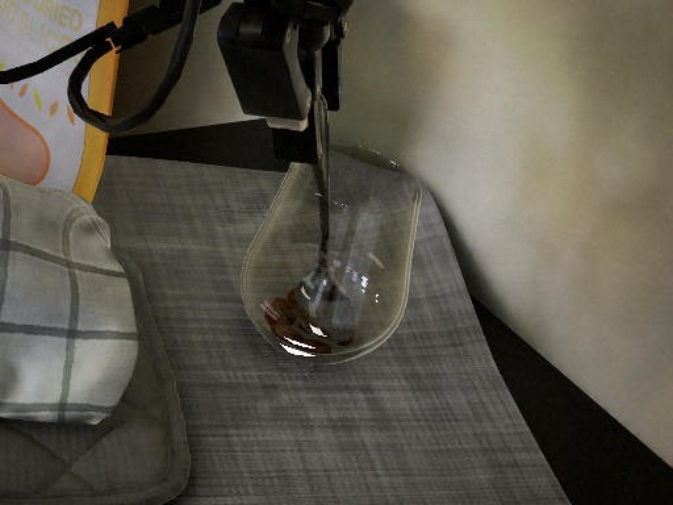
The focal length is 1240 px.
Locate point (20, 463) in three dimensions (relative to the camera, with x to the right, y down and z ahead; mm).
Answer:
(-141, 94, 556)

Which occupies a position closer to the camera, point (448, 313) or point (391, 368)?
point (391, 368)

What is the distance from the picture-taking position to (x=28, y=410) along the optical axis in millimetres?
573

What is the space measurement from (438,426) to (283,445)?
92 mm

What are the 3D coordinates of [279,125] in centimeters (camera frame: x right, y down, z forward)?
(-2.5, -5.5, 54.4)

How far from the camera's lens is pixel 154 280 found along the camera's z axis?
71.6 cm

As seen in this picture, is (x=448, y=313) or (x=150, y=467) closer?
(x=150, y=467)

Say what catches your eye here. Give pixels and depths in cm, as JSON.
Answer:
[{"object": "clear glass cup", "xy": [312, 278], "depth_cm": 63.4}]

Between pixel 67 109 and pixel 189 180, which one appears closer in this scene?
pixel 67 109

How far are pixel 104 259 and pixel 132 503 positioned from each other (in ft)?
0.415

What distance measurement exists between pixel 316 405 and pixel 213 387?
0.055 m

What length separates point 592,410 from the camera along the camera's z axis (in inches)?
28.28

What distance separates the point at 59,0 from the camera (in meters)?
0.656

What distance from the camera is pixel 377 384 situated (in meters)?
0.686

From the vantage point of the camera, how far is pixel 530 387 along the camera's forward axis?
723mm

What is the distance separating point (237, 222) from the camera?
79.0 centimetres

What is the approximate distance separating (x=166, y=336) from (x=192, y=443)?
85 millimetres

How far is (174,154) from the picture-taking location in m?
0.846
